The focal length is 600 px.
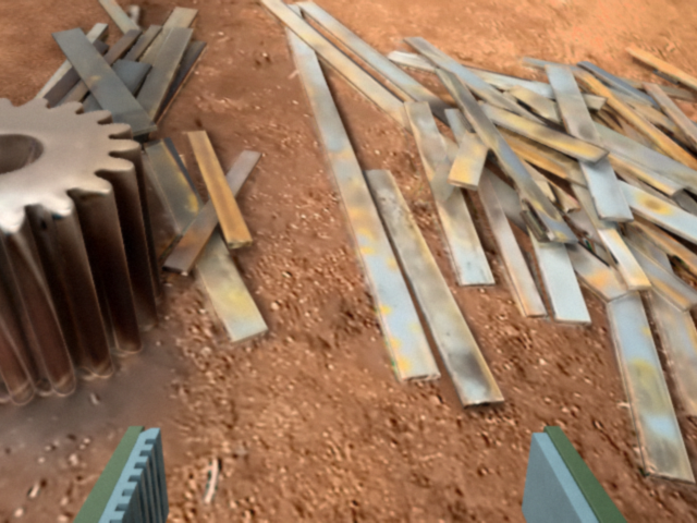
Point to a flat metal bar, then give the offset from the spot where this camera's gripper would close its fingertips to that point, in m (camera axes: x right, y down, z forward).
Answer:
(525, 187), offset (0.178, -0.123, 0.466)

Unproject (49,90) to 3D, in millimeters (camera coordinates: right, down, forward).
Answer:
(-358, -204, 699)

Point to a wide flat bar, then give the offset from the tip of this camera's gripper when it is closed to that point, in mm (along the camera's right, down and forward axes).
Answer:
[106,85], offset (-290, -261, 564)

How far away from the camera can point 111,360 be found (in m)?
0.416

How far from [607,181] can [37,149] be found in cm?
52.7

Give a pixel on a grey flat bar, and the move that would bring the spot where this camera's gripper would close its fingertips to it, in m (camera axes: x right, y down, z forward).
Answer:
[440,307], offset (0.078, -0.011, 0.363)

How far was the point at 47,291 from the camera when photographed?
1.160 ft

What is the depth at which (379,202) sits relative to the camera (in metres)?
0.610

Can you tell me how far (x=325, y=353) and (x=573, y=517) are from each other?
349 mm

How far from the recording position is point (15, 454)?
366mm

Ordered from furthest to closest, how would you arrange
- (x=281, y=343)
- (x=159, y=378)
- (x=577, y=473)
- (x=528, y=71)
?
1. (x=528, y=71)
2. (x=281, y=343)
3. (x=159, y=378)
4. (x=577, y=473)

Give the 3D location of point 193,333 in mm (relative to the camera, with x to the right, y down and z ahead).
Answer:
(-120, 56, 456)

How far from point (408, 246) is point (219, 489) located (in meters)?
0.283

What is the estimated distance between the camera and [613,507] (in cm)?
11.5

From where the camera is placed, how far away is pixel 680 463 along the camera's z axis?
0.418 m

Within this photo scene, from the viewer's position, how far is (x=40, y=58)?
2.579 feet

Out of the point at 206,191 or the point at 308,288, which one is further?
the point at 206,191

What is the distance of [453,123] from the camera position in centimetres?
71.7

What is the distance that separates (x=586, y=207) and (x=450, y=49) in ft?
1.338

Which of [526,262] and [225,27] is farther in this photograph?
[225,27]
